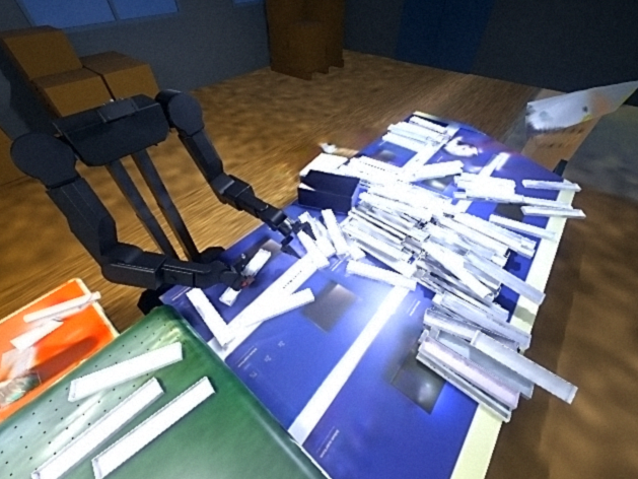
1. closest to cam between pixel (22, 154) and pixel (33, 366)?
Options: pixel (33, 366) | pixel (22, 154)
pixel (22, 154)
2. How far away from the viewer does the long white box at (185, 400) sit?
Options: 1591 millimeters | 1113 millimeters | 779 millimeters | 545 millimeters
779 millimeters
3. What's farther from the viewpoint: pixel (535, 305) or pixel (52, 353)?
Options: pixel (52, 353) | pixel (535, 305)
pixel (535, 305)
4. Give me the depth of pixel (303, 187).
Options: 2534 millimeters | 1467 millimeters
1467 millimeters
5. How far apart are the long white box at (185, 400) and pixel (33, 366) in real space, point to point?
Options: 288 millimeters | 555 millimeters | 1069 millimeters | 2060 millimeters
555 millimeters
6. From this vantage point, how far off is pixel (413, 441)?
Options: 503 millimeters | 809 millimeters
809 millimeters
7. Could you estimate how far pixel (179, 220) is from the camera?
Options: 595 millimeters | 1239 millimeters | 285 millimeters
1239 millimeters
